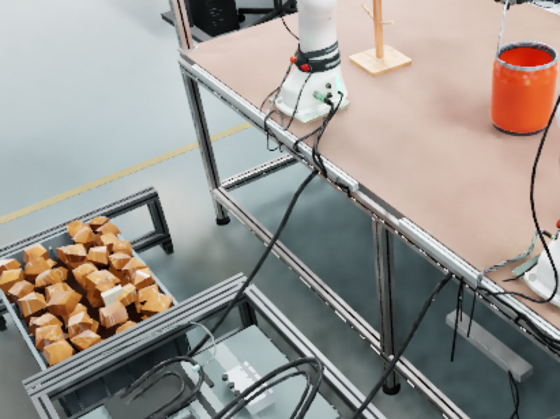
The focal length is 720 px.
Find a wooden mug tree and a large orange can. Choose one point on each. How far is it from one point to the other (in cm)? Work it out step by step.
Wooden mug tree: pixel (380, 63), depth ≈ 237.7 cm
Large orange can: pixel (518, 113), depth ≈ 196.5 cm
Difference in the image plane ≈ 45.2 cm
Depth difference = 237.7 - 196.5 = 41.2 cm
Straight-line distance = √(difference in the image plane² + depth difference²) = √(45.2² + 41.2²) = 61.2 cm
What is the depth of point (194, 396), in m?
1.94
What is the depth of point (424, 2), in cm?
280.2
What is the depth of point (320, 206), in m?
3.12
